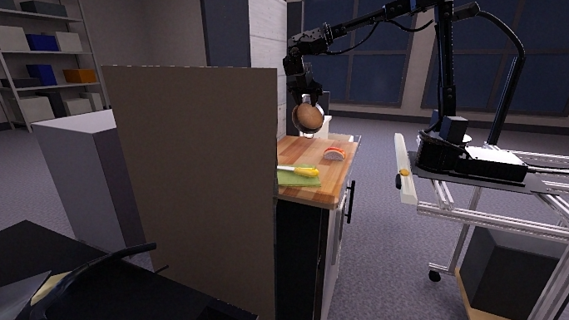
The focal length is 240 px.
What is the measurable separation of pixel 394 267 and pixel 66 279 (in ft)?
3.726

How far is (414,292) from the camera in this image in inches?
38.04

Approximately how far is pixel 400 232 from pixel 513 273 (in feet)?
1.909

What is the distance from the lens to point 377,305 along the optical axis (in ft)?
3.000

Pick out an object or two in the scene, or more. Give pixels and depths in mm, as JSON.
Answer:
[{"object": "knife", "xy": [307, 170], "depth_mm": 535}]

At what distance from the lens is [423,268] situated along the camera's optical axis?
1.072 metres

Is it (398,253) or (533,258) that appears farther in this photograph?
(398,253)

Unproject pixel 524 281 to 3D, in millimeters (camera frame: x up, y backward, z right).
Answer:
(-355, -717, 705)

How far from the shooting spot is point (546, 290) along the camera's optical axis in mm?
459

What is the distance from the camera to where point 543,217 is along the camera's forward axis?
1.421 metres

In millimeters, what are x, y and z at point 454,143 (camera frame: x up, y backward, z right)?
(36, -517, 364)

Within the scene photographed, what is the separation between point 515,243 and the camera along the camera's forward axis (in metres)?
0.720

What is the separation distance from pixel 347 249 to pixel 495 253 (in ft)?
1.902

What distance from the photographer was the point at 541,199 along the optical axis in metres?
0.490

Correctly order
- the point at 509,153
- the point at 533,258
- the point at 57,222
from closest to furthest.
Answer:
the point at 509,153
the point at 533,258
the point at 57,222

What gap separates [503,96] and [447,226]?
0.886 metres

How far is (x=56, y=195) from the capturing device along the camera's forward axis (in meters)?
1.633

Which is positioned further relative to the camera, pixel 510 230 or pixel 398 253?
pixel 398 253
